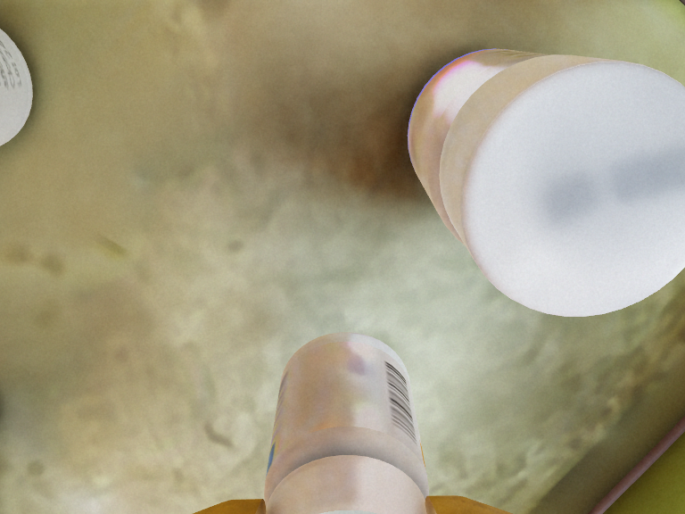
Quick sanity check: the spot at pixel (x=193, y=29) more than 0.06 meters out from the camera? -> Yes.
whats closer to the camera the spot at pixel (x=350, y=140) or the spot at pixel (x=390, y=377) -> The spot at pixel (x=390, y=377).
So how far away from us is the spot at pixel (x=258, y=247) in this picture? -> Somewhere near 0.149 meters.
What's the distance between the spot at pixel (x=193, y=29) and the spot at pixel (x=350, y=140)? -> Approximately 0.040 meters.
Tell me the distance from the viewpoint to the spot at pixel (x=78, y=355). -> The depth is 0.158 meters.
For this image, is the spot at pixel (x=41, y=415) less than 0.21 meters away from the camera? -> Yes.
